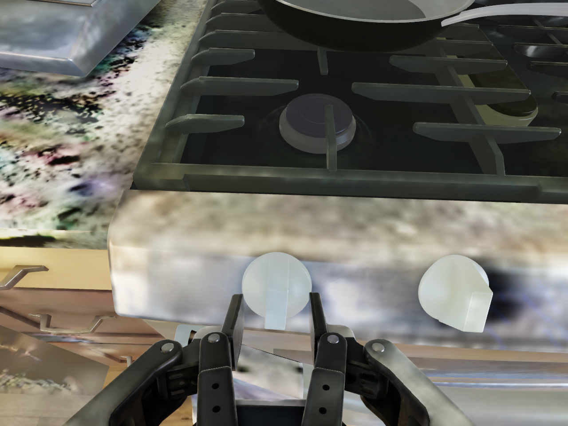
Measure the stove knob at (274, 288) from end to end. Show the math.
Physical size ~ 5.0 cm
Edge pixels: (248, 265), (300, 311)
Size in the image = sqrt((300 - 248)**2 + (311 - 265)**2) = 69 px
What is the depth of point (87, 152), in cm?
27.5
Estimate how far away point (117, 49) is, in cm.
38.3
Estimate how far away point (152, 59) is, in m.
0.372
